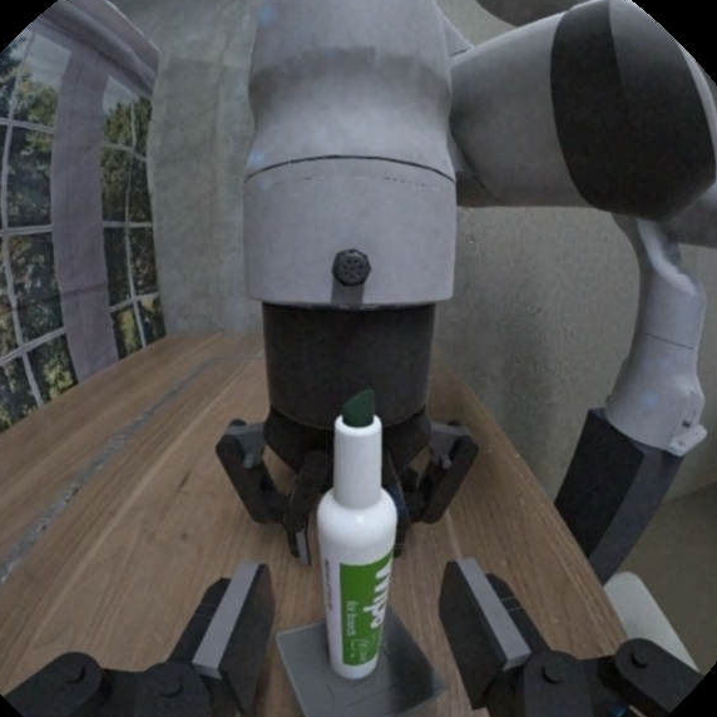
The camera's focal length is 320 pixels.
Q1. please estimate depth for the dark grey block at (350, 705)
(Unit: inches) Digits only.
A1. 2.7

Q2. Which is further off, the surface at (75, 384) or the surface at (443, 325)?
A2. surface at (443, 325)

Q3. Give me the direct distance from the dark grey block at (350, 705) to the surface at (411, 602). (Unit: inches) Digits only.
A3. 4.1

Q4. In this picture, how far from the camera is the surface at (411, 602) in inches? Digits only.
A4. 6.4

